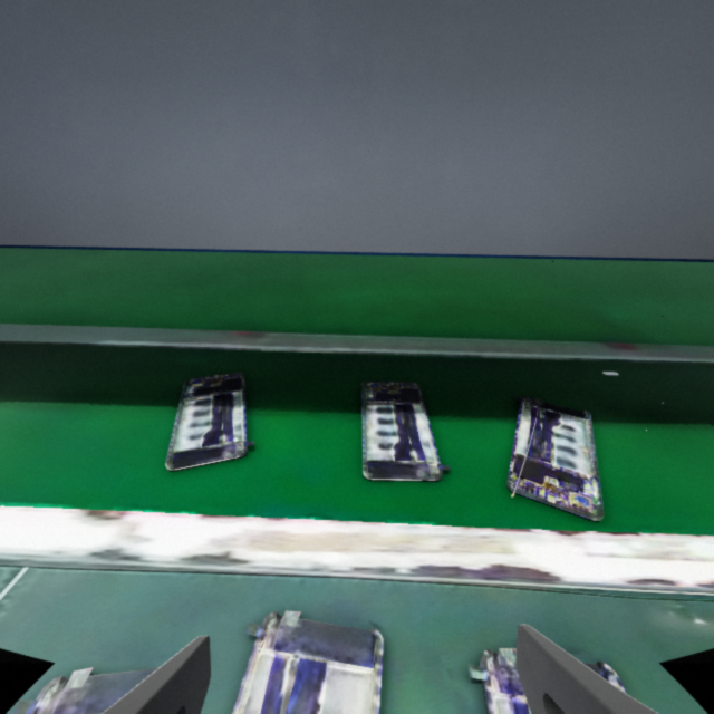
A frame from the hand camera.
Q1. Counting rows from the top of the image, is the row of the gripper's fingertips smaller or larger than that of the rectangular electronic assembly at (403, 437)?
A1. larger

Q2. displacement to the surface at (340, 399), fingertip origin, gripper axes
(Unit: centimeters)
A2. left 2.2 cm / up 0.5 cm / forward 33.9 cm

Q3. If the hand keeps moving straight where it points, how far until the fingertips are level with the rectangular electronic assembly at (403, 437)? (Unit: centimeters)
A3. 26.8 cm

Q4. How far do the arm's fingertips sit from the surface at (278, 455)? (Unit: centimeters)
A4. 26.4 cm

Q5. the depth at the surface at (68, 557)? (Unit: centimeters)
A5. 25.4 cm

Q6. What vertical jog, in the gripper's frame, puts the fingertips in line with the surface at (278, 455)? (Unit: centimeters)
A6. down 3.4 cm

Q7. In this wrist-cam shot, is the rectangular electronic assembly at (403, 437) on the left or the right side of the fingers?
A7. right

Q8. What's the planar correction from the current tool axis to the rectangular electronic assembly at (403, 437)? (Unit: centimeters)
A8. right 4.7 cm / down 2.2 cm

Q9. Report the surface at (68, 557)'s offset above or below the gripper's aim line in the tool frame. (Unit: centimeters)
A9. down 7.3 cm

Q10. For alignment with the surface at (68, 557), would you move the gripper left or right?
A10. left

